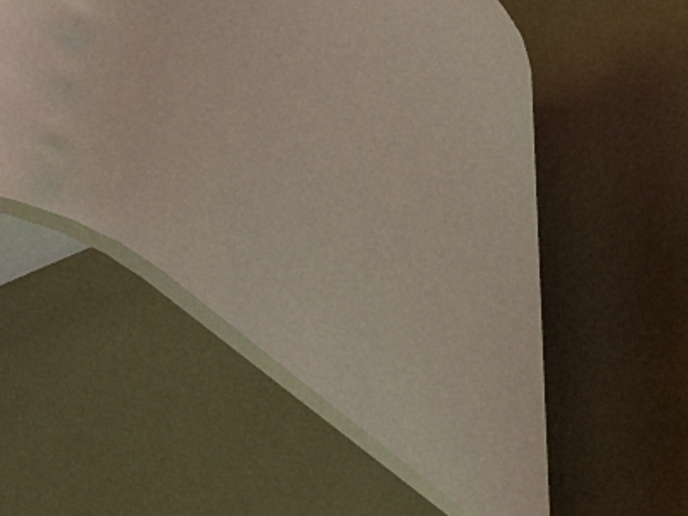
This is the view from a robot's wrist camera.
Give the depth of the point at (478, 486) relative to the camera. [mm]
Close to 151 mm.

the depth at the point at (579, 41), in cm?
Depth: 22.8 cm.

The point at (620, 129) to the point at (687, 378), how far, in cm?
4.4 cm or so.

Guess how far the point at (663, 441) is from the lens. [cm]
Around 18.2 cm.

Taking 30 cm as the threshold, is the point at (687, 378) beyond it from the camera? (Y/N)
N.

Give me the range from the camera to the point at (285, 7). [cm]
It's 14.8 cm away.

